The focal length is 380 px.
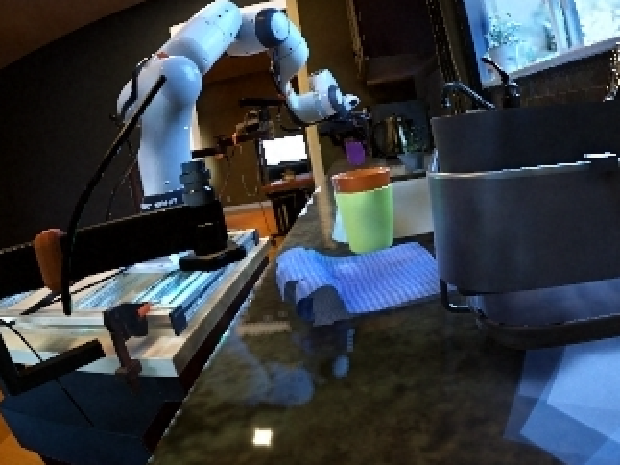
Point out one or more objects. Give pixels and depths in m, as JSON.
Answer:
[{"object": "dish rack", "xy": [524, 246], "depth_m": 0.181}, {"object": "blue striped dish cloth", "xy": [354, 277], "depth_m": 0.408}, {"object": "cutlery box", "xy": [576, 129], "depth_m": 0.156}, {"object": "light green plastic cup", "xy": [361, 218], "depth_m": 0.461}]

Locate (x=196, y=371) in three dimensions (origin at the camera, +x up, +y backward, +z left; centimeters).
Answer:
(-21.4, -53.8, 17.5)

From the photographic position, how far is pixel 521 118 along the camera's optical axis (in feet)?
0.539

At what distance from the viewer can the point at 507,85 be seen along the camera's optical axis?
76.0cm

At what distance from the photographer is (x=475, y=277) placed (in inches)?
7.94

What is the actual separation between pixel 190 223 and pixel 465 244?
0.159 meters

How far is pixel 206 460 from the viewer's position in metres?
0.181

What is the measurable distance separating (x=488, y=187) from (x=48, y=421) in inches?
43.12

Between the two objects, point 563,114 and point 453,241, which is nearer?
point 563,114

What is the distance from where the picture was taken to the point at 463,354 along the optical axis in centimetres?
23.3

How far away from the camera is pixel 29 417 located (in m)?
0.759

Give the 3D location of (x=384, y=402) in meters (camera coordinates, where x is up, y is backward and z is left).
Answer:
(-0.102, -0.207, -0.043)

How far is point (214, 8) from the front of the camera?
0.712 m

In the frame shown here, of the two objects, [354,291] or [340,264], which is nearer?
[354,291]

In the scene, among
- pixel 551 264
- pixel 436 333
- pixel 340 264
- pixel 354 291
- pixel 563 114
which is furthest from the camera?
pixel 340 264

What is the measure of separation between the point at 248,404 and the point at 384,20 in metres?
1.755

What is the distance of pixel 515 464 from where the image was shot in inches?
5.30

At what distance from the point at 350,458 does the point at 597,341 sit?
0.178 m
